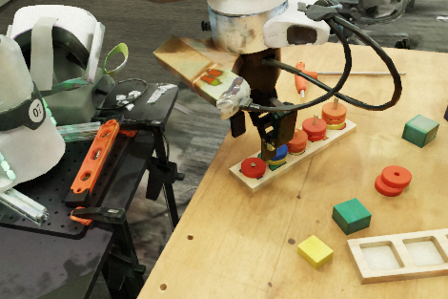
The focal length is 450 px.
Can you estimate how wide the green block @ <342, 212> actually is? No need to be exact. around 4 centimetres
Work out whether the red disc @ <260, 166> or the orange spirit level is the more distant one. the orange spirit level
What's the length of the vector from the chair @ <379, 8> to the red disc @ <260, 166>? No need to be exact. around 157 centimetres
